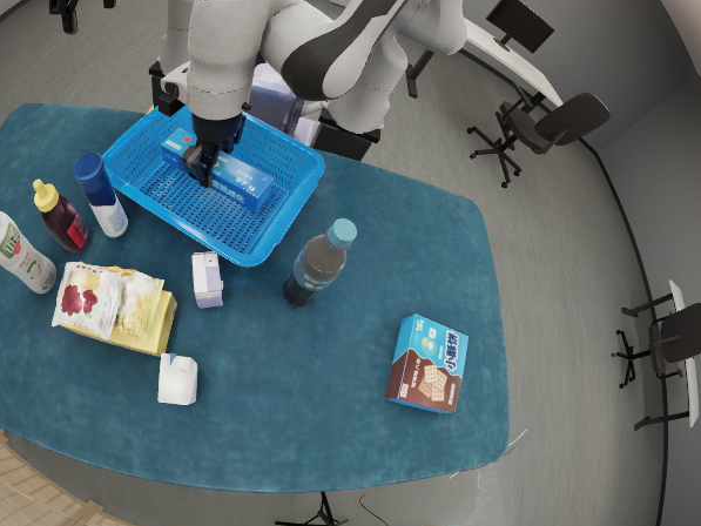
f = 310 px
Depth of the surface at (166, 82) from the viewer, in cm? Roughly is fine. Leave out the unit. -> 32
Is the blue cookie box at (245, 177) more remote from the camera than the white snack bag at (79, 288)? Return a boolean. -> true
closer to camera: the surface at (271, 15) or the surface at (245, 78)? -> surface at (271, 15)
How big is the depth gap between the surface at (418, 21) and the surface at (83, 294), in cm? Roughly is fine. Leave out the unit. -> 19
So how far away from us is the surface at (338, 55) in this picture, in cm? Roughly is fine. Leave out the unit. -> 27
